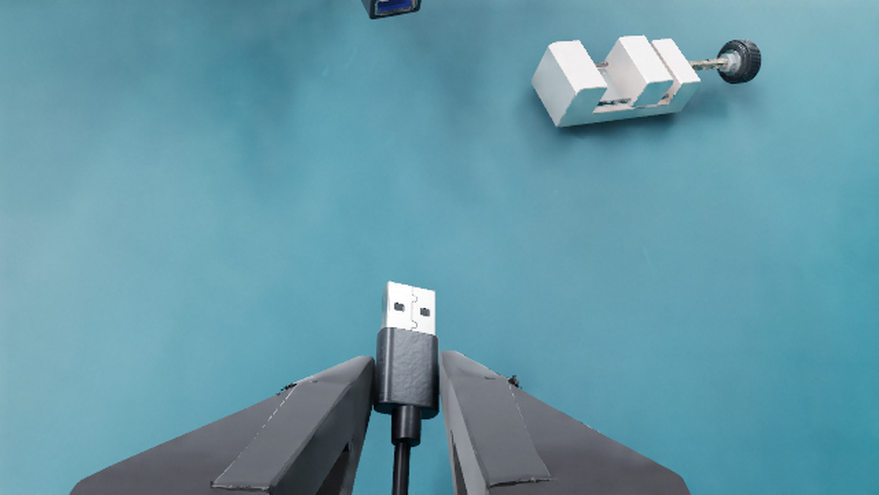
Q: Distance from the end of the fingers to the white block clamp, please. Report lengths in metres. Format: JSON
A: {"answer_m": 0.19}
